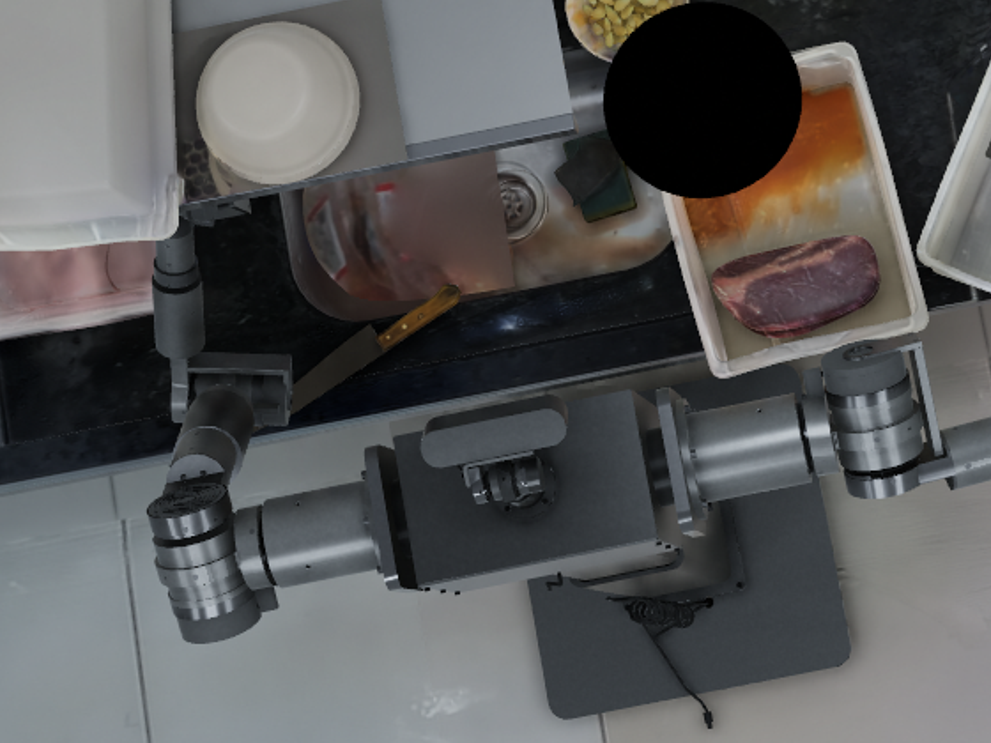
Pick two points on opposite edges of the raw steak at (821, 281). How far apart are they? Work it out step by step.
True size ≈ 21.0 cm
Endpoints: (722, 304), (879, 268)
Size in pixels = √((879 − 722)² + (304 − 268)²) = 161 px
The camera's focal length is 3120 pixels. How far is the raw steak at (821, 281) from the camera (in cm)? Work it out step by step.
Distance from the camera = focal length × true size ÷ size in pixels = 3120 × 21.0 ÷ 161 = 407.0 cm
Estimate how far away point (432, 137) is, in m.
3.551
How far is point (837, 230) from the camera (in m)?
4.123
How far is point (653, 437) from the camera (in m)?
3.510
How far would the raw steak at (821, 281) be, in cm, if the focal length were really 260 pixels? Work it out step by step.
Distance from the camera = focal length × true size ÷ size in pixels = 260 × 21.0 ÷ 161 = 33.9 cm
